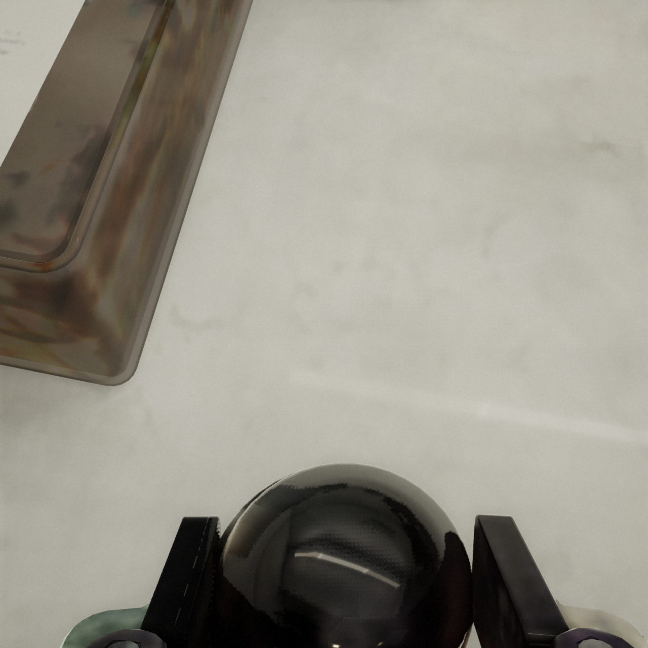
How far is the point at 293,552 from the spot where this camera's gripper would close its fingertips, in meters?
0.033

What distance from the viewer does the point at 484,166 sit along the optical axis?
0.255 m

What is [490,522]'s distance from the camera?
0.440 feet

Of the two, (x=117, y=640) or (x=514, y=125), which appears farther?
(x=514, y=125)

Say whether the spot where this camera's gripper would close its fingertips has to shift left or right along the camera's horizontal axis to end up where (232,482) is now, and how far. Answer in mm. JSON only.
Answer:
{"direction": "left", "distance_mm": 30}

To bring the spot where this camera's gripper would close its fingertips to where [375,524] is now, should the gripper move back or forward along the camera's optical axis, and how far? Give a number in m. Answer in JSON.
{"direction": "back", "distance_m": 0.025}

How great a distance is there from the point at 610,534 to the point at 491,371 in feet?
0.181

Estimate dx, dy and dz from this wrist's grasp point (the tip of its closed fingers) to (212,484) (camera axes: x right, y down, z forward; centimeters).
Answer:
(-3.5, 0.0, 6.0)

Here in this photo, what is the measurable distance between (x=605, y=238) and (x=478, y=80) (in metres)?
0.080

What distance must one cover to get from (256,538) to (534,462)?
0.374ft

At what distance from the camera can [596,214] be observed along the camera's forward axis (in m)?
0.246

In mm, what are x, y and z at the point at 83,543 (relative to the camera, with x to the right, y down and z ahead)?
(-65, 59, 196)

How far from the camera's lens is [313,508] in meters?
0.119

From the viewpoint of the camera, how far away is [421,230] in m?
0.243

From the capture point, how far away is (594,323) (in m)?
0.227

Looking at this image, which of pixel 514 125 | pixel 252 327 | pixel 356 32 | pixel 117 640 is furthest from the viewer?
pixel 356 32

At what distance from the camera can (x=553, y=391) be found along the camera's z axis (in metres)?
0.216

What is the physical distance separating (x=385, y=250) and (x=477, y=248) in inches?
1.19

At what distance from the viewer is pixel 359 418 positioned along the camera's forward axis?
0.696ft

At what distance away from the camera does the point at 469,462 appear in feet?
0.676

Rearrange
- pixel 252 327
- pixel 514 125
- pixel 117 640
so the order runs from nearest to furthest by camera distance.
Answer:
pixel 117 640 < pixel 252 327 < pixel 514 125

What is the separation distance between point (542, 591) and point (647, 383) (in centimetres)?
12.4

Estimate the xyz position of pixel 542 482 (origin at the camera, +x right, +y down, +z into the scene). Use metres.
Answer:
(0.061, 0.044, 0.204)

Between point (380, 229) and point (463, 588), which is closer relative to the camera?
point (463, 588)

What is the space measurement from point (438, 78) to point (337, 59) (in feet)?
0.129

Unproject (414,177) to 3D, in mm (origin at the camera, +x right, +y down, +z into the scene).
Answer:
(32, -51, 253)

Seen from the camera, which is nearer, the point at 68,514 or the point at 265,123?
the point at 68,514
